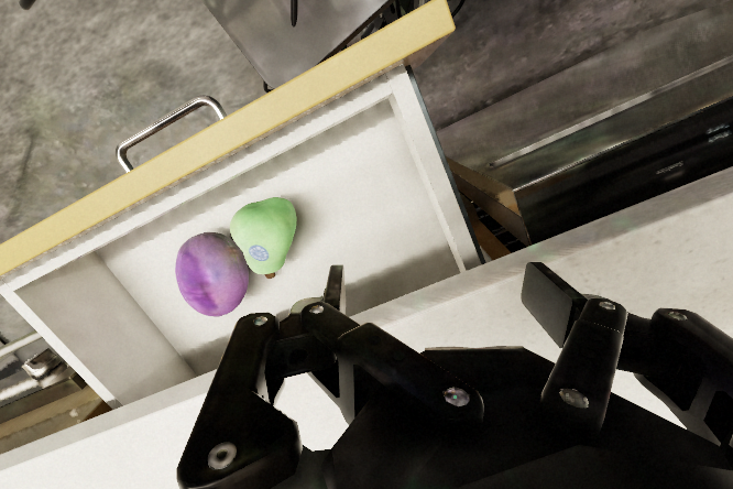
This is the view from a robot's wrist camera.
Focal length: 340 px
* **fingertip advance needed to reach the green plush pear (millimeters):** 125
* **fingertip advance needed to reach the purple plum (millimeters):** 133
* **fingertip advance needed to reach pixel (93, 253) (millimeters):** 191
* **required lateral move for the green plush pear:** left
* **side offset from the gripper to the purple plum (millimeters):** 188 to the left
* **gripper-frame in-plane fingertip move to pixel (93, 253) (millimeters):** 341 to the left, 73 down
